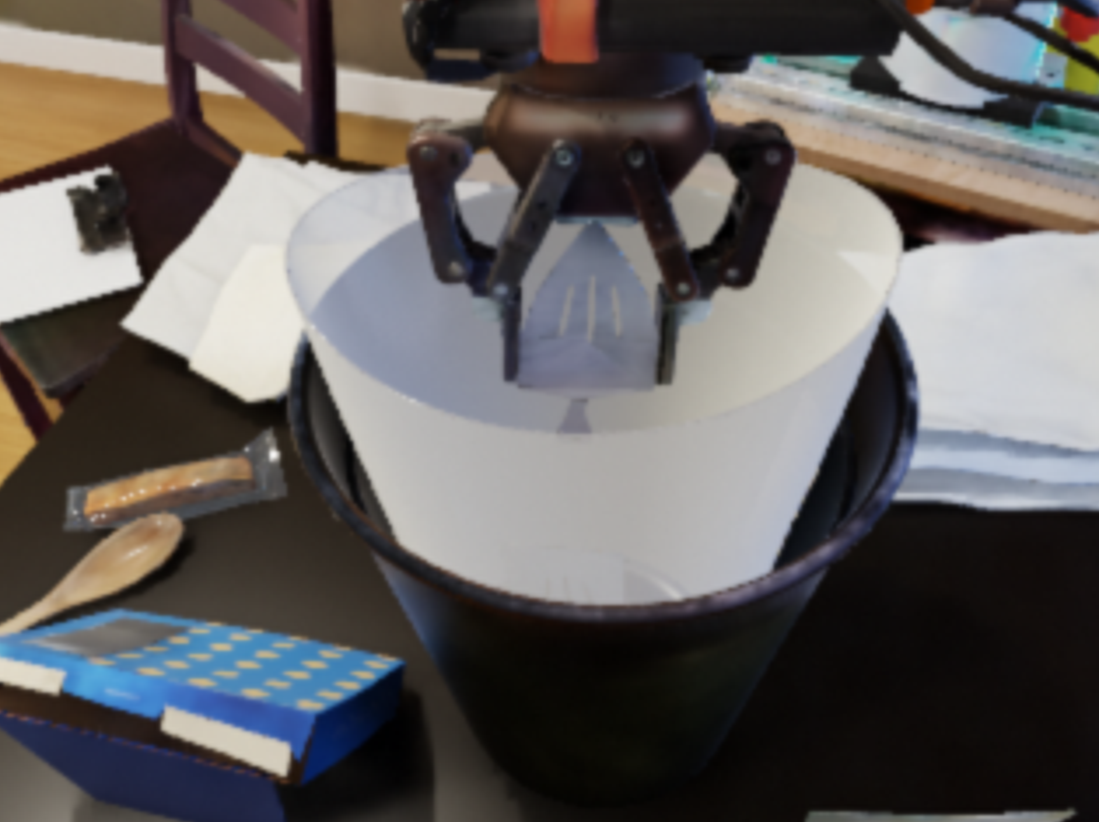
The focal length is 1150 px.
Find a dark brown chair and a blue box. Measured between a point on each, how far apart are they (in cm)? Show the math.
Dark brown chair: pixel (190, 152), depth: about 172.7 cm
Blue box: pixel (260, 711), depth: about 55.0 cm
Difference across the image: about 57.6 cm
Depth difference = 172.7 - 55.0 = 117.7 cm
Distance = sqrt(difference across the image^2 + depth difference^2) = sqrt(57.6^2 + 117.7^2) = 131.0 cm
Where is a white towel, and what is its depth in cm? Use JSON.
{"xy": [1034, 417], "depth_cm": 80.8}
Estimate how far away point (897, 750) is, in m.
0.66
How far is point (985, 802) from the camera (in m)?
0.63
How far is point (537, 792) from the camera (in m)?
0.65
